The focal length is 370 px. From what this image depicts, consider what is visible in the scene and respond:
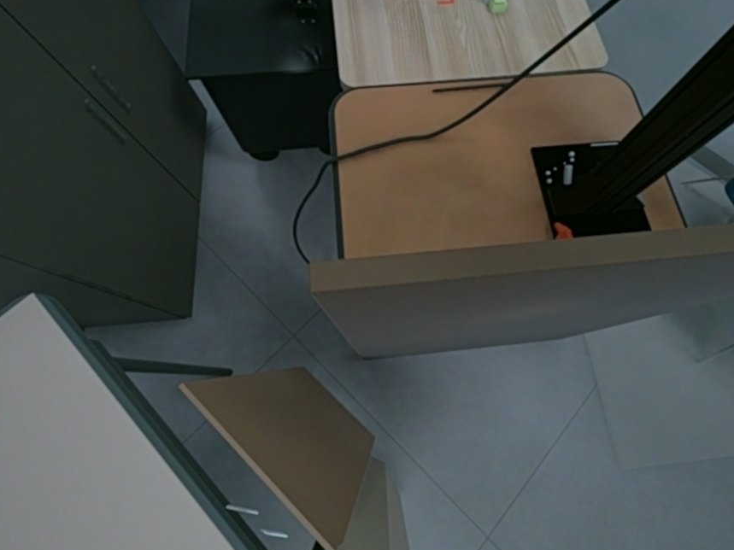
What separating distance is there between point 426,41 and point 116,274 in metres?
0.947

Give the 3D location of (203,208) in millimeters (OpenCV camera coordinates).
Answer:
(-653, -272, 1543)

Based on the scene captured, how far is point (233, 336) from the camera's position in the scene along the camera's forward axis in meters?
1.396

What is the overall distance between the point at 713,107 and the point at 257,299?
1.343m

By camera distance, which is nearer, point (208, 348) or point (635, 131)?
point (635, 131)

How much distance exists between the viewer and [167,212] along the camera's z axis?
1.249 meters

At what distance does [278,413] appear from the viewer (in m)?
0.785

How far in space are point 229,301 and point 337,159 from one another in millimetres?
912

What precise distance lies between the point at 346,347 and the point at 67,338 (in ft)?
2.886

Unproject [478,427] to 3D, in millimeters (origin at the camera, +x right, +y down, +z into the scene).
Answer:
(383, 517, 1278)

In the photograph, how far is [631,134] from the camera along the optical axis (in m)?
0.508

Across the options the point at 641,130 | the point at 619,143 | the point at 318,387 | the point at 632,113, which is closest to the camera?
the point at 641,130

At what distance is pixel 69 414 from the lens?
1.835 feet

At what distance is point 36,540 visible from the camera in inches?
20.46

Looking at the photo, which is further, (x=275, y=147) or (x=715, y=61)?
(x=275, y=147)

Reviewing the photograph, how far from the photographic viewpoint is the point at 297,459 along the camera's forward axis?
67.5 cm

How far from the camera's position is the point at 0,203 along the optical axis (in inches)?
27.64

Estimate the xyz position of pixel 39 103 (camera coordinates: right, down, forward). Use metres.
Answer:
(-0.663, -0.352, 0.791)

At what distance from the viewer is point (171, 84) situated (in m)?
1.326

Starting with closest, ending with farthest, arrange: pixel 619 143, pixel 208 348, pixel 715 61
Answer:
pixel 715 61 < pixel 619 143 < pixel 208 348

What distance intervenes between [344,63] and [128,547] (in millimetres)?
886

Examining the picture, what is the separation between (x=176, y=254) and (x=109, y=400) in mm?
818

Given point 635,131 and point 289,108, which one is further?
point 289,108
